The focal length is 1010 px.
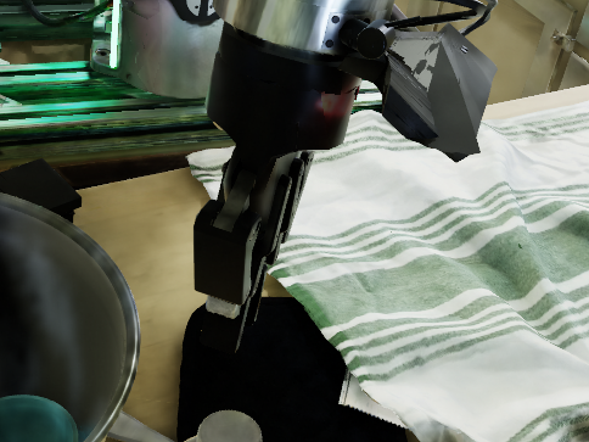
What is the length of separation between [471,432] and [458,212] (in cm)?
25.2

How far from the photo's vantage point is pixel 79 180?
1024 mm

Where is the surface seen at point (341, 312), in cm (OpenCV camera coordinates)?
(3.5, 6.7, 75.9)

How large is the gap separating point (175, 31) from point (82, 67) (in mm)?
130

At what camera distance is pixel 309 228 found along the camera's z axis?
33.94 inches

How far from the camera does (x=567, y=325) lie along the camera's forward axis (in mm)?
805

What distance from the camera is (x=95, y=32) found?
1.09 metres

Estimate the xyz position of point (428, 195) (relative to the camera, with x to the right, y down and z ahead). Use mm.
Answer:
(121, -23, 906)

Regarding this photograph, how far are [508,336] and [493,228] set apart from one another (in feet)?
0.47

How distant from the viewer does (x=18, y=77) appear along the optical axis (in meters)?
1.03

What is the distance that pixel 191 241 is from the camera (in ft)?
2.74

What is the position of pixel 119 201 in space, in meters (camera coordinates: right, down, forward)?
(-0.147, -0.017, 0.862)

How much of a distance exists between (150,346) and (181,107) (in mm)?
358

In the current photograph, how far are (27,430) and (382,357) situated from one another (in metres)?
0.24

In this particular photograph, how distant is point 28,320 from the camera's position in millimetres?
668

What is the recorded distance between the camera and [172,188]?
34.86 inches

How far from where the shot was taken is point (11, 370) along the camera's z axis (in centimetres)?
67.6
